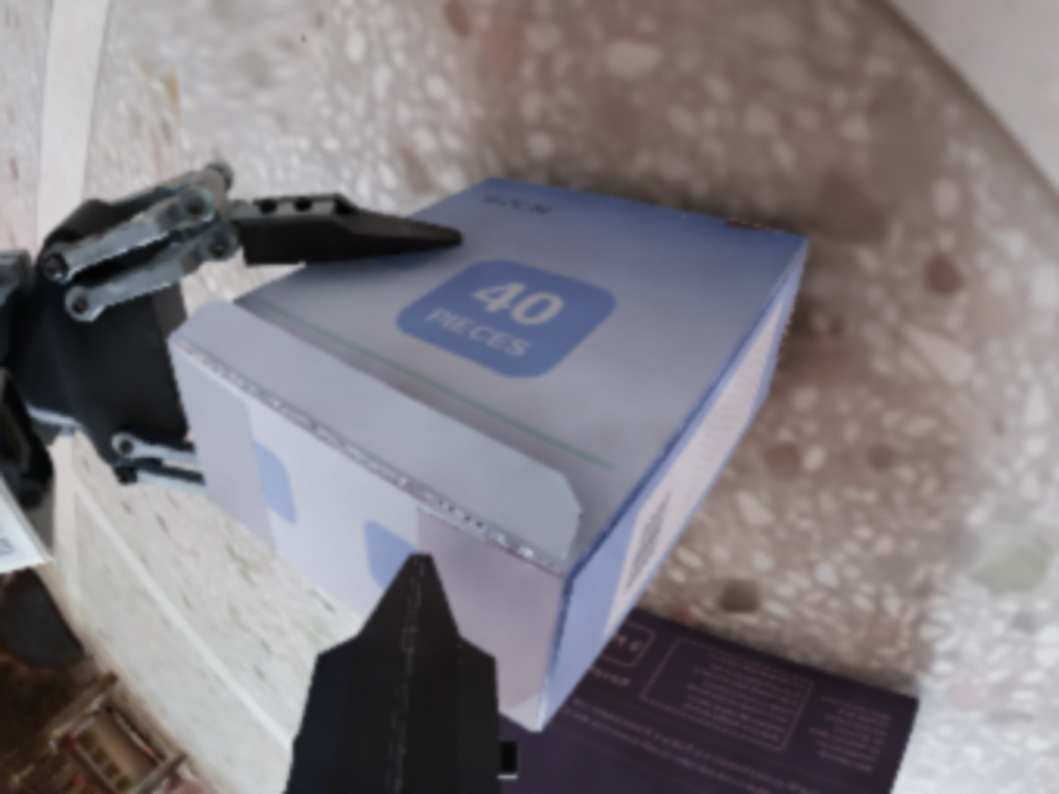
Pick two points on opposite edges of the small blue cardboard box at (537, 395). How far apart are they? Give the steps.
True size ≈ 11.3 cm
Opposite edges: (340, 261), (700, 507)
Size in the image = √((700 − 340)² + (507 − 261)²) = 436 px
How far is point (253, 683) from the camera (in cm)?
78.9
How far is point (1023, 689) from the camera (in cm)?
20.3
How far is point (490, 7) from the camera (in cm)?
23.3
